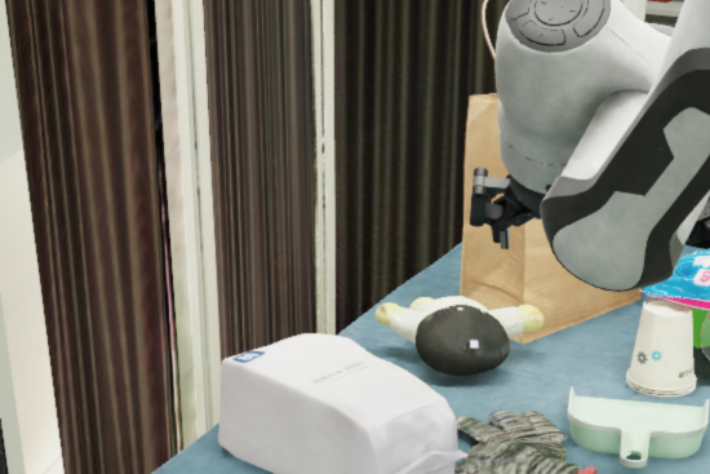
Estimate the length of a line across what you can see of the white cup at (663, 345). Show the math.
True span: about 6.0 cm
Endpoints: (636, 339), (692, 353)
Span in pixels = sqrt((692 - 636)^2 + (353 - 339)^2) = 58 px
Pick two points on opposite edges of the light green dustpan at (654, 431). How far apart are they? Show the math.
True span: about 12.6 cm
Endpoints: (570, 424), (703, 436)
Span in pixels = sqrt((703 - 570)^2 + (436 - 424)^2) = 134 px
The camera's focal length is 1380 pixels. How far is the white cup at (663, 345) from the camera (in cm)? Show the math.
Distance from the camera = focal length * true span / span in pixels = 1380 * 6.0 / 58 = 142.8 cm
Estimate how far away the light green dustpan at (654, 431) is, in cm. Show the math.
Distance from the camera = focal length * true span / span in pixels = 1380 * 12.6 / 134 = 129.8 cm
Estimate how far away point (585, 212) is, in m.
0.885
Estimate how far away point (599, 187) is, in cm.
86.2
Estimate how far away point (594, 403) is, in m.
1.410
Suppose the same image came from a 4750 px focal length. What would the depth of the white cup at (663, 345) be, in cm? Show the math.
Distance from the camera = focal length * true span / span in pixels = 4750 * 6.0 / 58 = 491.4 cm
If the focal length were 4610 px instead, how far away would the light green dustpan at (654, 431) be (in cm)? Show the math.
Distance from the camera = focal length * true span / span in pixels = 4610 * 12.6 / 134 = 433.5 cm
